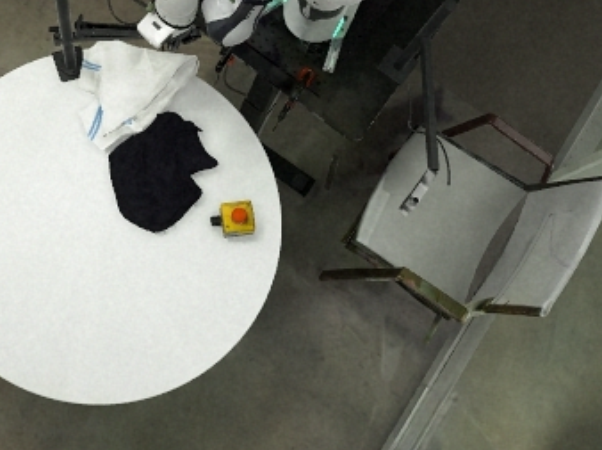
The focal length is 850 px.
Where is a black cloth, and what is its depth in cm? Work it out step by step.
Position in the image: (143, 160)
Edges: (128, 138), (193, 204)
Apparent size = √((193 - 128)² + (204 - 138)²) = 93 px
True size ≈ 23.3 cm
Depth = focal length · true size / apparent size = 850 · 23.3 / 93 = 213.0 cm
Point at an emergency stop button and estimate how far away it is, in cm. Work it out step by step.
Position in the image: (232, 217)
Edges: (210, 222), (254, 216)
Apparent size = √((254 - 210)² + (222 - 216)²) = 44 px
True size ≈ 11.1 cm
Depth = focal length · true size / apparent size = 850 · 11.1 / 44 = 214.4 cm
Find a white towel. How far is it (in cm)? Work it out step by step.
Position in the image: (120, 95)
Edges: (131, 134), (141, 48)
Apparent size = √((141 - 131)² + (134 - 48)²) = 87 px
True size ≈ 23.3 cm
Depth = focal length · true size / apparent size = 850 · 23.3 / 87 = 227.6 cm
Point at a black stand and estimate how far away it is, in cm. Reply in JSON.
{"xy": [68, 54], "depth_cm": 205.7}
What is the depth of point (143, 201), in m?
2.096
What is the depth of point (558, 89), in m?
3.067
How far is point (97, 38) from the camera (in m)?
1.996
